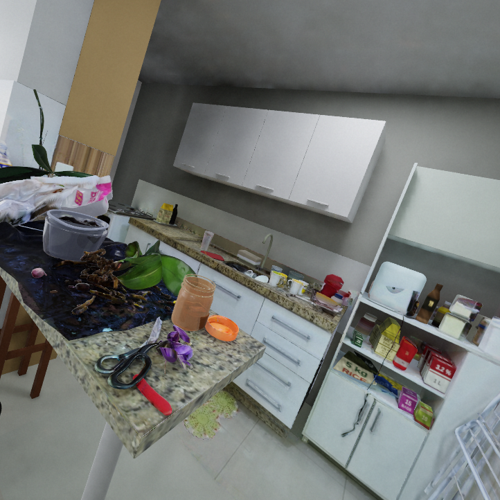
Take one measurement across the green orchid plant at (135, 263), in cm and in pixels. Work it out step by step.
Real size ≈ 26.9 cm
Edge pixels: (81, 257), (194, 271)
Size in the image = sqrt((194 - 81)^2 + (271 - 257)^2) = 114 px
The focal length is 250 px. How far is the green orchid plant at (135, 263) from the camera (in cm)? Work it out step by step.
Depth = focal length * real size / size in the image = 250 * 26.9 / 114 = 59.0 cm
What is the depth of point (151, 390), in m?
0.342
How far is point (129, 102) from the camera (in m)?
1.477
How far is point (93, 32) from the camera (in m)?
1.224
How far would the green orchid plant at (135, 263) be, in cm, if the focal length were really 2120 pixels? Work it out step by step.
Depth = focal length * real size / size in the image = 2120 * 26.9 / 114 = 500.2 cm
